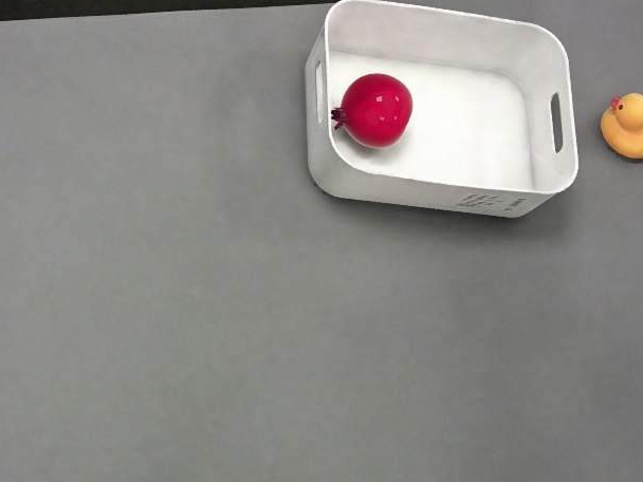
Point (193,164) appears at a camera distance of 1.9 m.
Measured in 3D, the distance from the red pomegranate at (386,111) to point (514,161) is 0.2 m.
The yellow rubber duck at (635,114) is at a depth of 2.0 m.
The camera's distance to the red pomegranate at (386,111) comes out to 1.9 m.
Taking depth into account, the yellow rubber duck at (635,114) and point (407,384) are 0.4 m apart.
